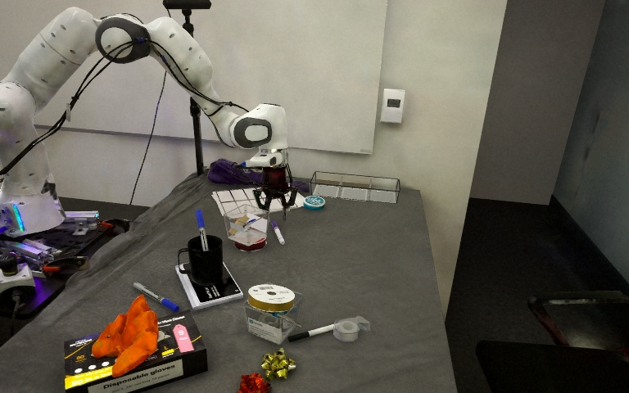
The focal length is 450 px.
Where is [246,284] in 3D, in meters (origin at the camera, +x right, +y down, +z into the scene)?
(-0.174, 0.227, 1.170)

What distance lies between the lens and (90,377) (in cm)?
78.9

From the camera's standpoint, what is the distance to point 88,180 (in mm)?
2067

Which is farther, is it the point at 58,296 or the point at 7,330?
the point at 7,330

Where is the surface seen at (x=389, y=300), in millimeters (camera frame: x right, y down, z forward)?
(187, 260, 1132)

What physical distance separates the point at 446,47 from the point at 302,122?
0.597m

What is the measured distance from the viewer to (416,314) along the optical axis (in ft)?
3.564

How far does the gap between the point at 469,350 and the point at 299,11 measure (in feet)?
5.231

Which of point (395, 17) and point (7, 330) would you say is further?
point (7, 330)

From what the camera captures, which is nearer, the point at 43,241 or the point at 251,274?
the point at 251,274

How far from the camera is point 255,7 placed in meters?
1.662

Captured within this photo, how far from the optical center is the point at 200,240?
45.20 inches

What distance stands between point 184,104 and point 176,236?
686mm

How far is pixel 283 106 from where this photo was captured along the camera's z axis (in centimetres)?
178.3

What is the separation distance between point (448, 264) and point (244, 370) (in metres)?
1.250

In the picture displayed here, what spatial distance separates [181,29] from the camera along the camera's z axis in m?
1.145

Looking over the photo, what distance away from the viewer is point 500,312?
228.6cm
